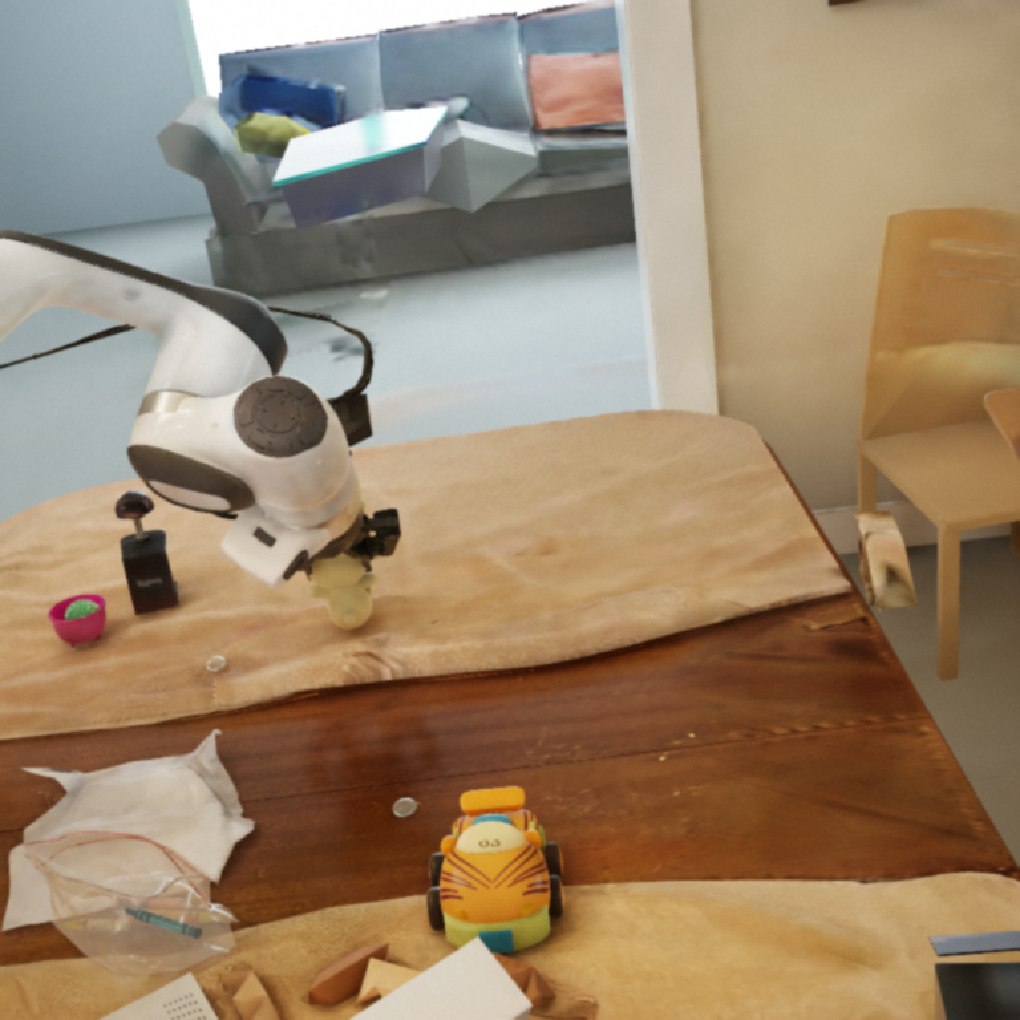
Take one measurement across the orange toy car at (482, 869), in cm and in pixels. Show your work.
True size ~ 9.9 cm
Edges: (429, 869), (562, 869)
Size in pixels = 562 - 429 = 133 px
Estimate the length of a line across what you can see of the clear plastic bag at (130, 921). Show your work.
True size ~ 9.9 cm
Edges: (130, 834), (130, 974)
Size in pixels = 974 - 834 = 140 px
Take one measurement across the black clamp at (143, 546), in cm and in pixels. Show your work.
True size ~ 13.4 cm
Edges: (130, 490), (159, 610)
Size in pixels = sqrt((159 - 130)**2 + (610 - 490)**2) = 123 px
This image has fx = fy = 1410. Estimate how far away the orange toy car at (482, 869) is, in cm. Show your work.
Distance = focal length * true size / size in pixels = 1410 * 9.9 / 133 = 105.0 cm
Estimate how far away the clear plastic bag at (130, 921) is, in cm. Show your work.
Distance = focal length * true size / size in pixels = 1410 * 9.9 / 140 = 99.7 cm
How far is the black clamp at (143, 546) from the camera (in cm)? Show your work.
Distance = focal length * true size / size in pixels = 1410 * 13.4 / 123 = 153.6 cm
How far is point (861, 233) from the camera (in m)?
2.741
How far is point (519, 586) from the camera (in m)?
1.471
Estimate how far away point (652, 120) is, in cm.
262.7
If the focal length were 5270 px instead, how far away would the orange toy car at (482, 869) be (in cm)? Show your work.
Distance = focal length * true size / size in pixels = 5270 * 9.9 / 133 = 392.3 cm
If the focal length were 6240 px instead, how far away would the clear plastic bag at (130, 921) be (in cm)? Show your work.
Distance = focal length * true size / size in pixels = 6240 * 9.9 / 140 = 441.3 cm
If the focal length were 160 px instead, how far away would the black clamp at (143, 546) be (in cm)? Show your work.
Distance = focal length * true size / size in pixels = 160 * 13.4 / 123 = 17.4 cm
